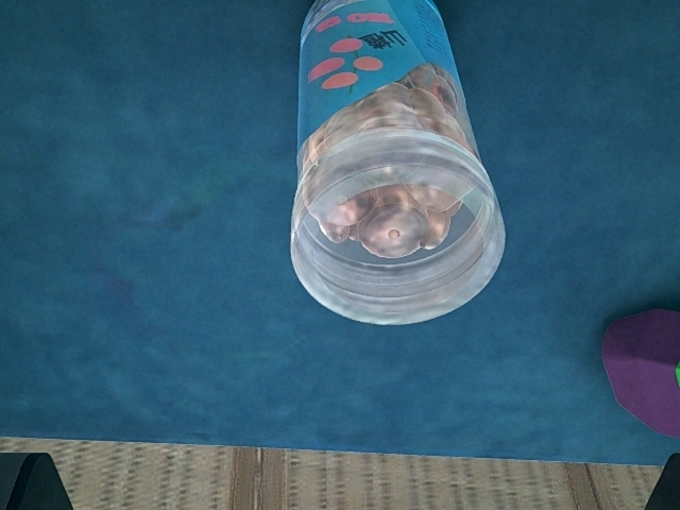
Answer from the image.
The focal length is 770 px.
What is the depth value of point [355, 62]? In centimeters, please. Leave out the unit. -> 21.2
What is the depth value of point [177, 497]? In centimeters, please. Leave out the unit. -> 89.1
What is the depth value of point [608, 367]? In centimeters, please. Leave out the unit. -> 36.4
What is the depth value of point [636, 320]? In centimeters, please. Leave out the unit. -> 35.7
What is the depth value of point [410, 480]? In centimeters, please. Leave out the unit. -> 102.0
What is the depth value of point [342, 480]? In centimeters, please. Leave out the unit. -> 98.9
